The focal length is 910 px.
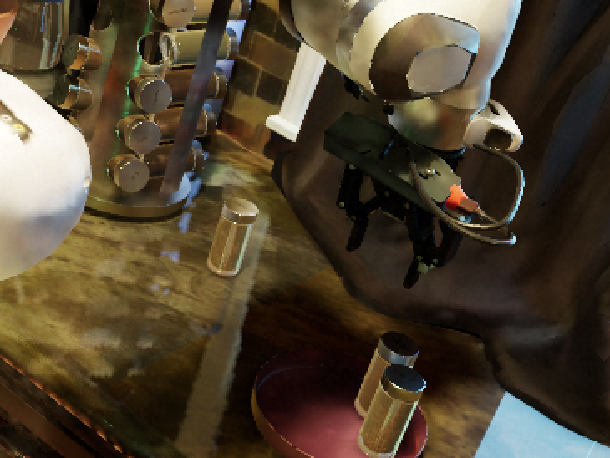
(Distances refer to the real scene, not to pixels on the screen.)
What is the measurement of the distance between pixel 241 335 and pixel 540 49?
1.758ft

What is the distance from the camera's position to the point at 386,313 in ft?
3.933

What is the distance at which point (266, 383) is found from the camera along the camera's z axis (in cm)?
99.9

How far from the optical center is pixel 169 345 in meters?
1.014

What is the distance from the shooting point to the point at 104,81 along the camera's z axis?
1.188 metres

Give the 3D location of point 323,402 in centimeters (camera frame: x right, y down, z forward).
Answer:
(2.2, 18.7, 100.0)

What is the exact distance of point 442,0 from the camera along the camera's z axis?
2.449 feet

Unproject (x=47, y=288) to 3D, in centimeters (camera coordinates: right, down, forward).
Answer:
(-28.4, 6.5, 103.9)

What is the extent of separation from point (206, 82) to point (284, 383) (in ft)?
1.373

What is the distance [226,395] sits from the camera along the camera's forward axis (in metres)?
0.968

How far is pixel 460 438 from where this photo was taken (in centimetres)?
101.8

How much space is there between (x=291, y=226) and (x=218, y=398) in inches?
16.82

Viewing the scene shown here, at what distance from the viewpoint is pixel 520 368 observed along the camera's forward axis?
3.706 ft

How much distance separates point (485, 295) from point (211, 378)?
16.96 inches

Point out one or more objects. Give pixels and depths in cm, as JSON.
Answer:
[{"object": "seasoning container", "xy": [224, 241], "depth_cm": 114.4}, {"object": "pink dish", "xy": [298, 396], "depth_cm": 99.5}]
